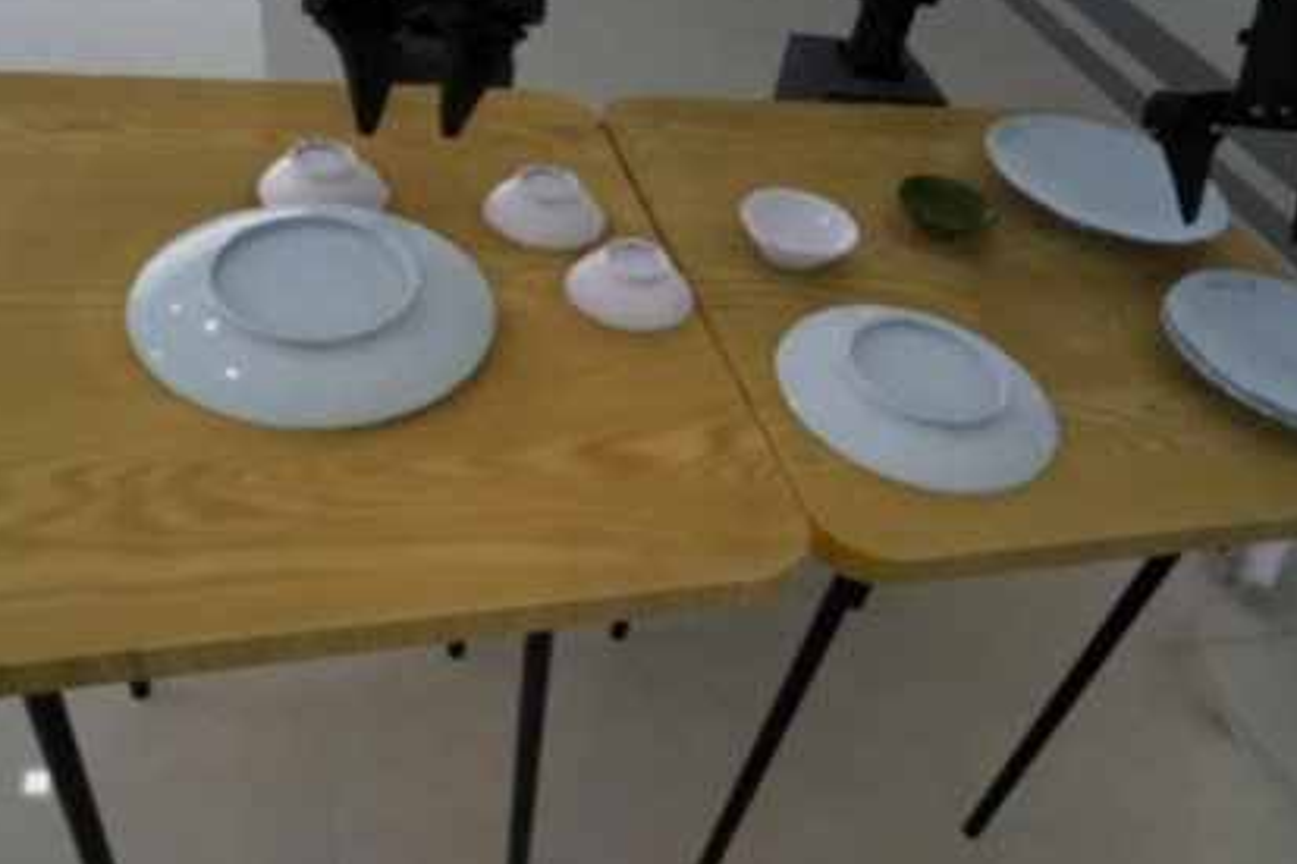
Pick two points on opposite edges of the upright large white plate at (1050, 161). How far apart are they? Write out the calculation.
Actual span: about 23.0 cm
Opposite edges: (986, 139), (1227, 219)
Span in pixels = sqrt((1227 - 986)^2 + (219 - 139)^2) = 254 px
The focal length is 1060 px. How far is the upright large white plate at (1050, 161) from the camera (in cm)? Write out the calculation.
Depth = focal length * actual span / span in pixels = 1060 * 23.0 / 254 = 96.0 cm
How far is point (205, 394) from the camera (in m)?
0.628
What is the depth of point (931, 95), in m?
1.121
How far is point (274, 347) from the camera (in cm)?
64.2
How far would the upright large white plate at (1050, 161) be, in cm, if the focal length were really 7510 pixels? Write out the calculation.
Depth = focal length * actual span / span in pixels = 7510 * 23.0 / 254 = 680.0 cm
